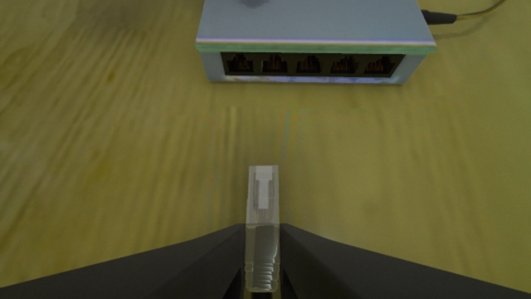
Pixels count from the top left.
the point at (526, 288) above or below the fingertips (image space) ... below
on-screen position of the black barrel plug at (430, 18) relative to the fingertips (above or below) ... above
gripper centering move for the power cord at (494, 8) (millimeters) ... right: 121 and up: 97
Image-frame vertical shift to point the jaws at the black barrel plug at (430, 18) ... up
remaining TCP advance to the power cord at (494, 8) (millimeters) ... 58
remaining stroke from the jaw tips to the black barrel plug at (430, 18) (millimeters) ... 55
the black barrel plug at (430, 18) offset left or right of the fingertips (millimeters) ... right: 86
